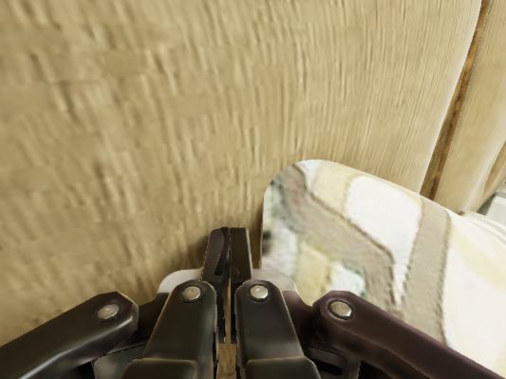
How much reach is still needed along the approach axis to get level with the spot at pixel (443, 203)? Use mm. Leave out the unit. -> 208
How far must the fingertips go to be at the spot at pixel (455, 66)? Use mm. Leave out the unit. -> 181
How far in front of the tool tip does the spot at pixel (305, 60) sit along the tool axis, ignoring sideways offset? Use mm. Leave out the unit. -> 7
Going by the picture from the wrist, should the gripper shift up or shift down to point at the spot at pixel (305, 60)? -> up
Which way must you shift to be aligned with the spot at pixel (305, 60): left or right? -> right
